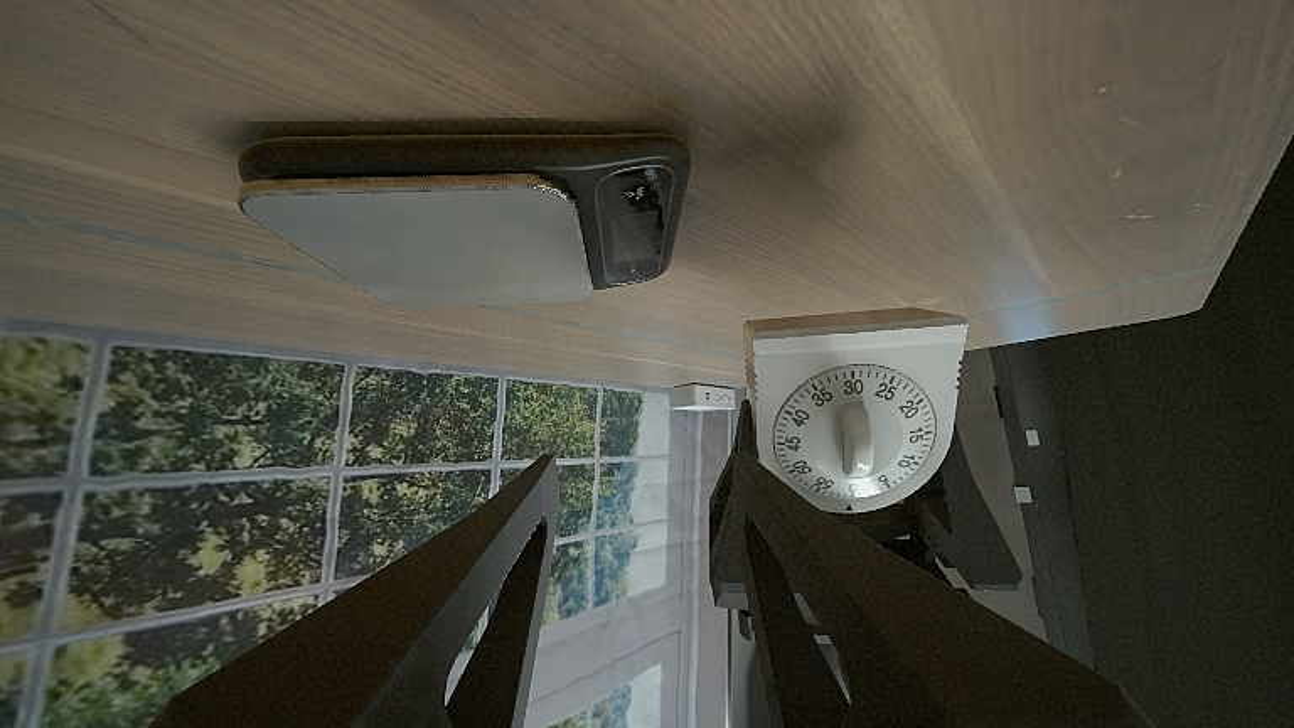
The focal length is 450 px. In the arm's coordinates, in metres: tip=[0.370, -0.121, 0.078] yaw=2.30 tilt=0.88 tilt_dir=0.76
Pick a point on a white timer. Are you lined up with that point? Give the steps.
White timer: pixel (846, 385)
Where the gripper would land, going straight down: (627, 4)
Offset right in the picture: about 0.081 m
Offset up in the picture: about -0.055 m
Picture right, in the arm's axes = (cos(yaw), sin(yaw)) = (cos(2.30), sin(2.30)) = (-0.666, 0.746)
Picture up, in the arm's axes = (-sin(yaw), cos(yaw)) = (-0.746, -0.666)
Move = offset right * picture right + offset up * picture up = 0.081 * (-0.666, 0.746) + (-0.055) * (-0.746, -0.666) = (-0.013, 0.097) m
New position = tip + move = (0.370, -0.121) + (-0.013, 0.097) = (0.357, -0.024) m
Distance to move = sqrt((-0.013)^2 + 0.097^2) = 0.098 m
Lined up (within 0.02 m)? 0.098 >= 0.02, so no
